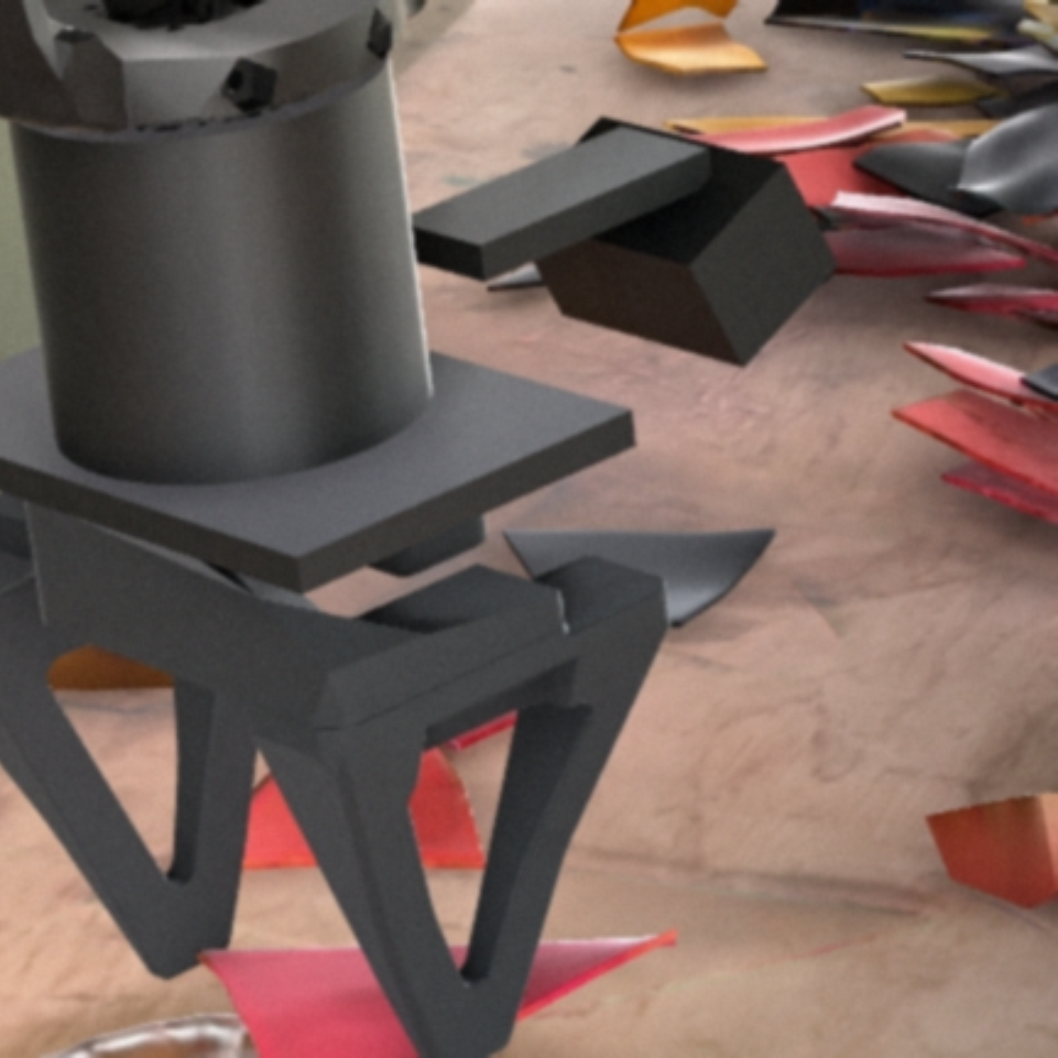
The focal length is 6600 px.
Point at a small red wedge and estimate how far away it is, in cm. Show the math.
Location: (1000, 863)
Edge pixels: (991, 801), (991, 893)
Apparent span = 893 - 801 = 92 px
True span: about 1.7 cm
Distance from the camera = focal length * true span / apparent span = 6600 * 1.7 / 92 = 122.0 cm
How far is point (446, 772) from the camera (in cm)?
125.7
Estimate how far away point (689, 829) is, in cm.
124.3
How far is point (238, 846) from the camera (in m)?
1.051
